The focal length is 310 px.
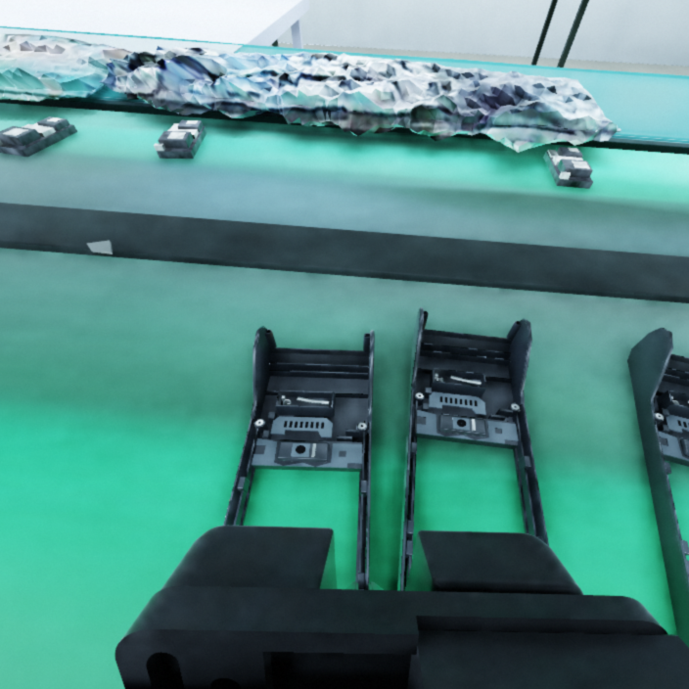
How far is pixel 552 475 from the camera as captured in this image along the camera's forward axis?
158 millimetres

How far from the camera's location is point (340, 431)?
18.1 cm

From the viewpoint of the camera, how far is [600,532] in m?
0.136

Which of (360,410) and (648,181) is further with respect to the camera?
(648,181)

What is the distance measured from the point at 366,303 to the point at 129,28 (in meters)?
0.998

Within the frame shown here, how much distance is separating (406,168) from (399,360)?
1.018 feet

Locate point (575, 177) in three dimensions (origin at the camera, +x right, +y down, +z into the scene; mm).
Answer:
(280, -185, 401)

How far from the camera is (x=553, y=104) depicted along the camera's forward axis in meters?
0.417

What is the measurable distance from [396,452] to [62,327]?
258 mm

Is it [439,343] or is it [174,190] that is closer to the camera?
[439,343]

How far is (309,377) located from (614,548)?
0.195 metres

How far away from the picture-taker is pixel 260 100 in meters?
0.506

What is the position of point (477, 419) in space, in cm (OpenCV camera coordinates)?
(8.1, 5.0, 17.6)

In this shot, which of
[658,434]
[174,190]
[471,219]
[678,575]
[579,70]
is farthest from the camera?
[579,70]

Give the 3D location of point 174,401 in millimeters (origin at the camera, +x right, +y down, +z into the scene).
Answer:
(-106, 43, 204)

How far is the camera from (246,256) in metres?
0.301

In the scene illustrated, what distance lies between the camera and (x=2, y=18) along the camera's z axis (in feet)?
3.054

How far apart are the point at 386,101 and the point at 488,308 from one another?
1.122 ft

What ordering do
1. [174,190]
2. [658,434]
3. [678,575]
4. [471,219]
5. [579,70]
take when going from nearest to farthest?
[678,575] → [658,434] → [471,219] → [174,190] → [579,70]

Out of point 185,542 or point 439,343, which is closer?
point 185,542

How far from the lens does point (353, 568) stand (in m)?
0.132

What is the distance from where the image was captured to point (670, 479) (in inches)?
6.03

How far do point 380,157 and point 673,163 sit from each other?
15.79 inches
